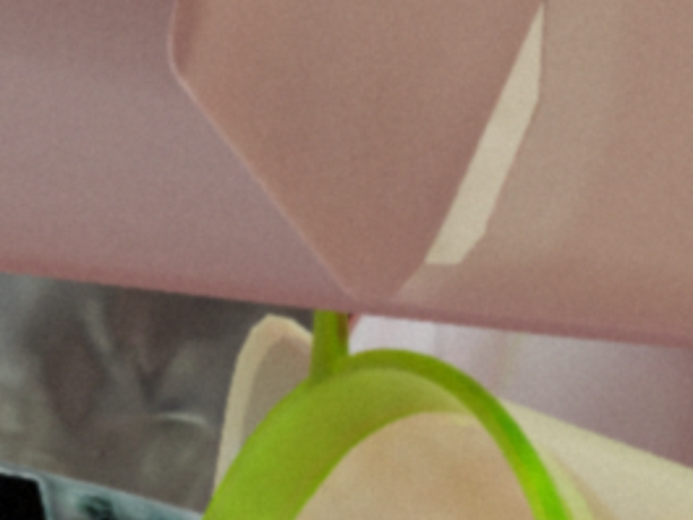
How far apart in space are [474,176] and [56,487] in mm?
350

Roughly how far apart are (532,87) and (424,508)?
0.418 ft

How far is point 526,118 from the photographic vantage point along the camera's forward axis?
16.9 cm

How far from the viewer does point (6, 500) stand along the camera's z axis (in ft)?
1.542

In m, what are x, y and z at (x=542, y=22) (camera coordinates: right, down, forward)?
(0.023, -0.029, 0.164)

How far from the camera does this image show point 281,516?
0.284 meters

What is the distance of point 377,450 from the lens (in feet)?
0.880

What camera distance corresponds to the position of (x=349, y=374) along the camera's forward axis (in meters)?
0.249

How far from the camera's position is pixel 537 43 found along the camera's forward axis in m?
0.165

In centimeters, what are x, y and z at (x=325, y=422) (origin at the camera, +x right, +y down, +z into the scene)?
(-0.4, 3.1, 26.6)

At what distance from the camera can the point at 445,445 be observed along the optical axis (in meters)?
0.257

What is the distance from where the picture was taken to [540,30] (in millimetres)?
164

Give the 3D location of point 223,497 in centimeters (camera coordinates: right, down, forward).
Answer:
(-2.4, 4.7, 28.2)

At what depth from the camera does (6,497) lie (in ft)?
1.546
